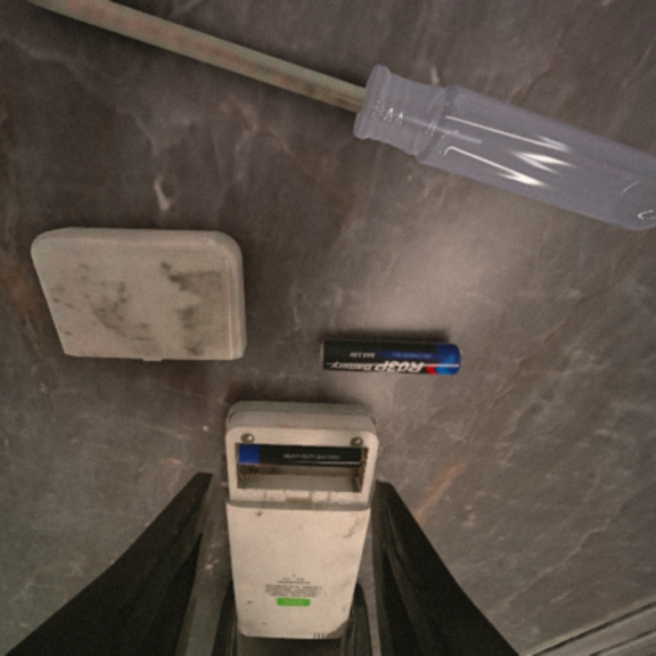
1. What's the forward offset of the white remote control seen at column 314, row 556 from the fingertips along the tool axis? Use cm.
approximately 1.2 cm
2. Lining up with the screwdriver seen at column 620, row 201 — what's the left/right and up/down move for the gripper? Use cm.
right 7.4 cm, up 8.2 cm
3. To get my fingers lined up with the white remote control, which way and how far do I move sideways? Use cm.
right 0.7 cm
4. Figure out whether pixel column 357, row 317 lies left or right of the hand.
right
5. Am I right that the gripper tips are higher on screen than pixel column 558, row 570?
yes
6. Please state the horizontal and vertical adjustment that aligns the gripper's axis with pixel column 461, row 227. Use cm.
right 4.6 cm, up 7.5 cm
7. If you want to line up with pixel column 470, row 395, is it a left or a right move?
right
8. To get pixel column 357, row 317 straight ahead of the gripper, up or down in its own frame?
up
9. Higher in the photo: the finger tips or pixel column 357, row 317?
pixel column 357, row 317
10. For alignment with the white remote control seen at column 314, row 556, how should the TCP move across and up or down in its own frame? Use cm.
right 0.7 cm, down 5.1 cm
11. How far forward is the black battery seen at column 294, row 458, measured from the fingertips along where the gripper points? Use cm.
approximately 1.3 cm
